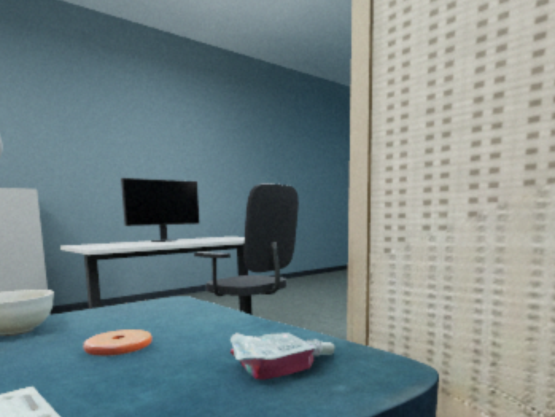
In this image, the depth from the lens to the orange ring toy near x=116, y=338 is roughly 0.591 metres.
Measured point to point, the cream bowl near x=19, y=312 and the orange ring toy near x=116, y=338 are 0.179 metres apart.
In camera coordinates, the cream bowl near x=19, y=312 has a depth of 0.652 metres.
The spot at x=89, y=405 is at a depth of 0.393 metres.
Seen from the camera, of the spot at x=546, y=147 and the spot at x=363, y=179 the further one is the spot at x=363, y=179.
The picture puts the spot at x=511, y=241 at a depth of 0.430 metres.
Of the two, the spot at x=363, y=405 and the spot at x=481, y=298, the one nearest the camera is the spot at x=363, y=405.
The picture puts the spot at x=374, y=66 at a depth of 0.585 metres.
